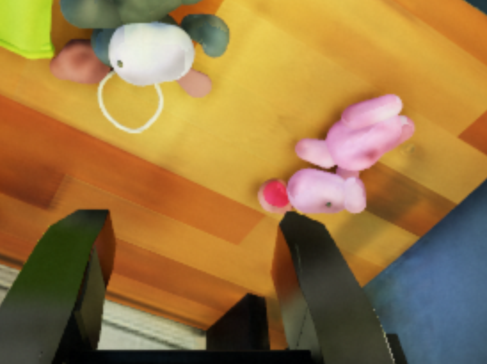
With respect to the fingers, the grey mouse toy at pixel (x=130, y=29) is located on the left.
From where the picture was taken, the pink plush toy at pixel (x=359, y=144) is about 0.189m away.
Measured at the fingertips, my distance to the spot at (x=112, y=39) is 0.074m.
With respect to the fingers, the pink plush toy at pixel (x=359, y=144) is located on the right.
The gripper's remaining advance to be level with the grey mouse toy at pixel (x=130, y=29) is 0.056m.
